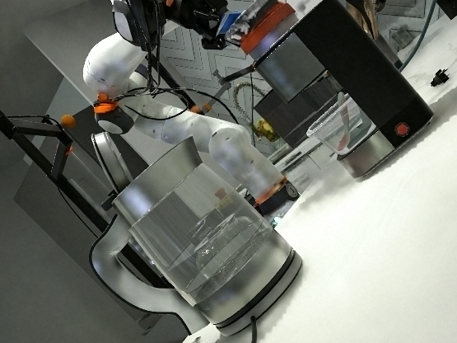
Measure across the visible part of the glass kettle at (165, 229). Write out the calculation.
Real size ~ 27.1 cm
Edge pixels: (95, 151), (241, 314)
Apparent size = sqrt((241 - 95)**2 + (314 - 151)**2) = 219 px
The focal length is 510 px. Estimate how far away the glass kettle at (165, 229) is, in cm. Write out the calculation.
Depth = focal length * real size / apparent size = 510 * 27.1 / 219 = 63.1 cm
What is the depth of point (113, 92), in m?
1.360
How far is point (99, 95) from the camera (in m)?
1.347
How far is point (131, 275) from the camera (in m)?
0.675
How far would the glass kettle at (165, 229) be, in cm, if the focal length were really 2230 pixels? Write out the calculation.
Depth = focal length * real size / apparent size = 2230 * 27.1 / 219 = 275.9 cm
